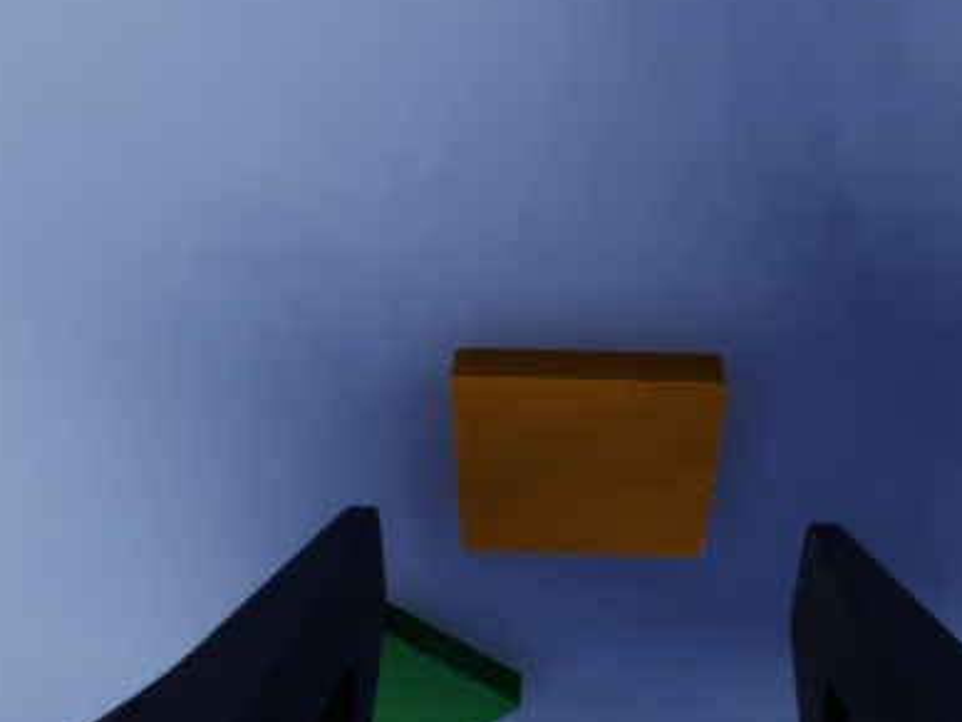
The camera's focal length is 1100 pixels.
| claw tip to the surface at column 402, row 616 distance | 3.4 centimeters. |
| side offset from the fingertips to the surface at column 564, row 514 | 0.3 centimeters to the left. |
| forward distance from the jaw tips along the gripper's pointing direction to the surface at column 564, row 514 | 0.6 centimeters. |
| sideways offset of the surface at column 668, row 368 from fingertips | 0.7 centimeters to the right. |
